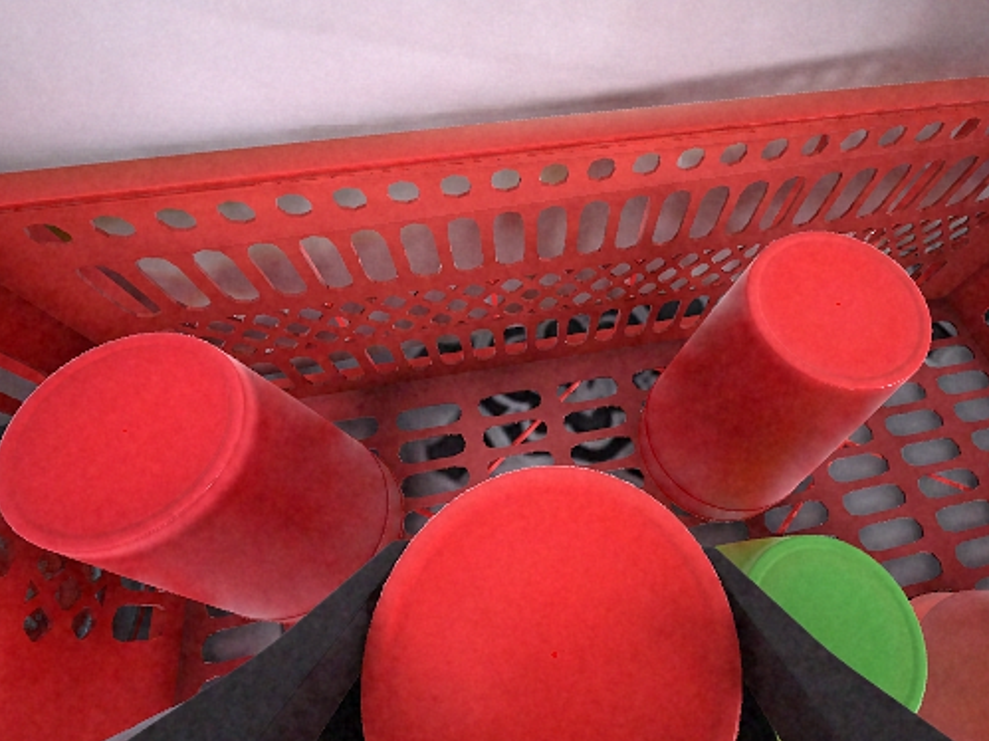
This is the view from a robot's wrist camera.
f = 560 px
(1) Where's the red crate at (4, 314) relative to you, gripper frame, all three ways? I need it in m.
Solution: 0.163 meters to the left, then 0.022 meters up, then 0.078 meters forward
